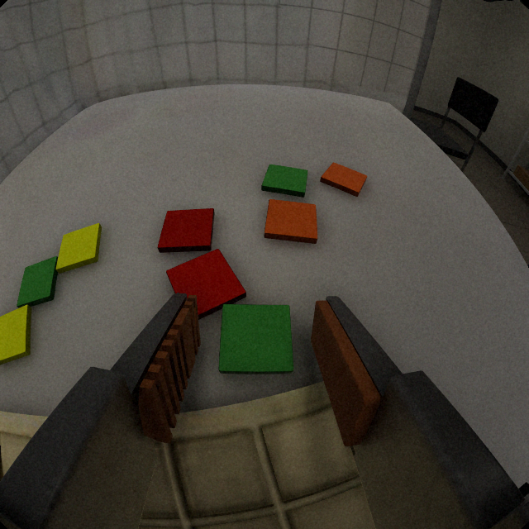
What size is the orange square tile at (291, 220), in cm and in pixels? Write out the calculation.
True size ≈ 2.5 cm
Edge pixels: (266, 218), (317, 224)
Size in pixels = √((317 − 266)² + (224 − 218)²) = 51 px
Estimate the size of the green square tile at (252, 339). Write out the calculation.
True size ≈ 2.5 cm
Edge pixels: (219, 339), (291, 339)
Size in pixels = 291 − 219 = 72 px
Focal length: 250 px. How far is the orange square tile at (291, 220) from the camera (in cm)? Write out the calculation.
Distance from the camera = focal length × true size ÷ size in pixels = 250 × 2.5 ÷ 51 = 12.3 cm
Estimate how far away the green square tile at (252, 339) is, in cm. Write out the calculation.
Distance from the camera = focal length × true size ÷ size in pixels = 250 × 2.5 ÷ 72 = 8.7 cm
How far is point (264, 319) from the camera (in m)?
0.089
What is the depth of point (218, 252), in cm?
10.6
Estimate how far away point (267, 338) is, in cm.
8.5
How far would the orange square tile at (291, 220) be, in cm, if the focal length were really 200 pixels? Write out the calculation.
Distance from the camera = focal length × true size ÷ size in pixels = 200 × 2.5 ÷ 51 = 9.8 cm
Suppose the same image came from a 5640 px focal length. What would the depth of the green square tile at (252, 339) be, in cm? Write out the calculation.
Distance from the camera = focal length × true size ÷ size in pixels = 5640 × 2.5 ÷ 72 = 195.8 cm
